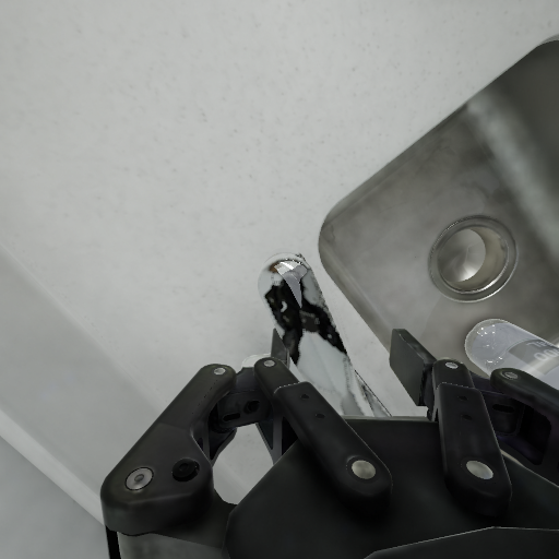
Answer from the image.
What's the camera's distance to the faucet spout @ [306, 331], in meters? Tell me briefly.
The range from the camera to the faucet spout @ [306, 331] is 0.131 metres.
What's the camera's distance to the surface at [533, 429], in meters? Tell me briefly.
The range from the camera to the surface at [533, 429] is 0.110 metres.
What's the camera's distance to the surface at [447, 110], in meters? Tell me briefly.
The range from the camera to the surface at [447, 110] is 0.242 metres.
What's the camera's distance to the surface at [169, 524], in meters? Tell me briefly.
The range from the camera to the surface at [169, 524] is 0.067 metres.
